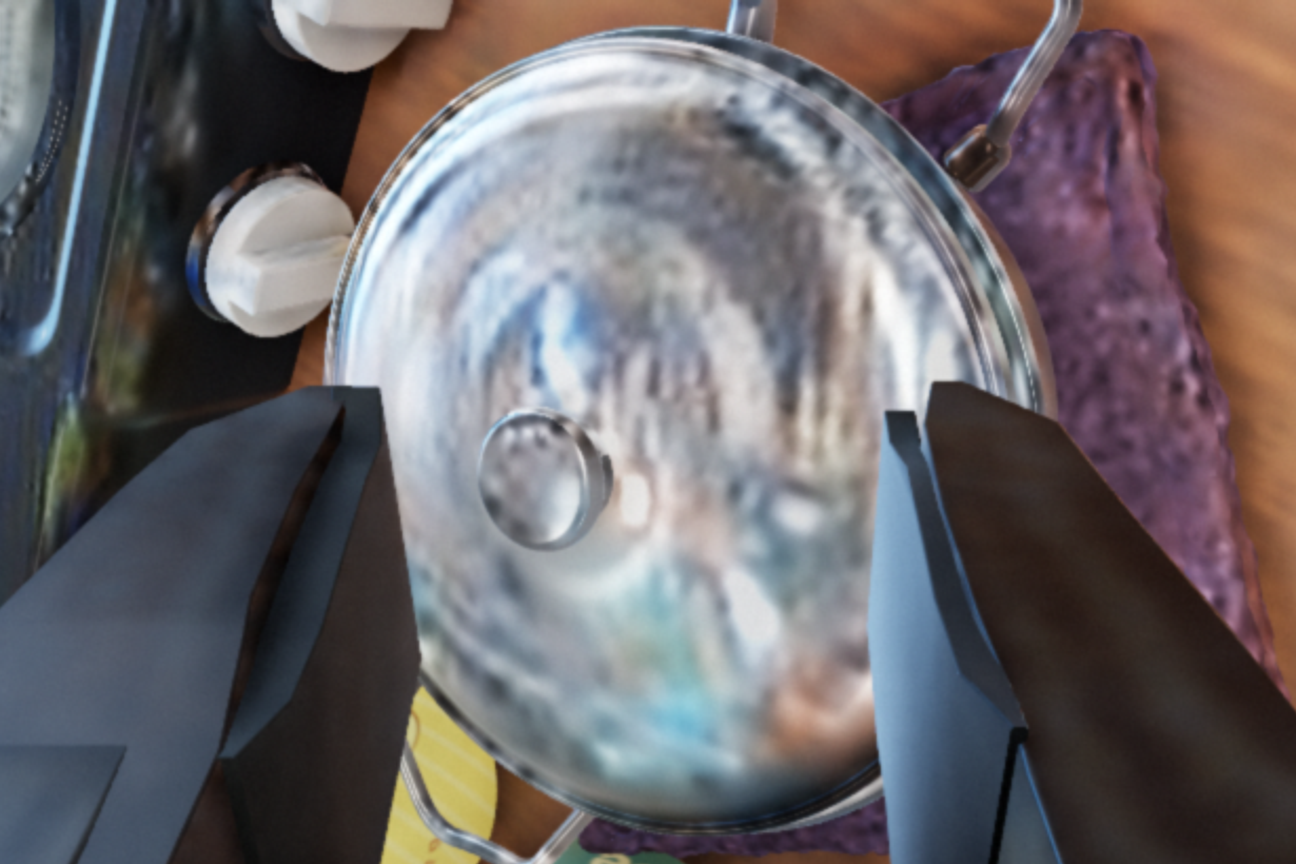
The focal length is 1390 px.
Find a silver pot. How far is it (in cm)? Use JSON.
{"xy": [966, 232], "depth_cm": 14.6}
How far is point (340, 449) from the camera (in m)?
0.090
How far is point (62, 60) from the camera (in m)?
0.222
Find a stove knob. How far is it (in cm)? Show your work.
Pixel: (281, 291)
Edges: (252, 332), (304, 177)
Size in the image = √((304 − 252)² + (332 − 177)²) = 163 px
Real size ≈ 2.8 cm
Depth = focal length × real size ÷ size in the image = 1390 × 2.8 ÷ 163 = 23.9 cm
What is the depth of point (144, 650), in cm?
6.9
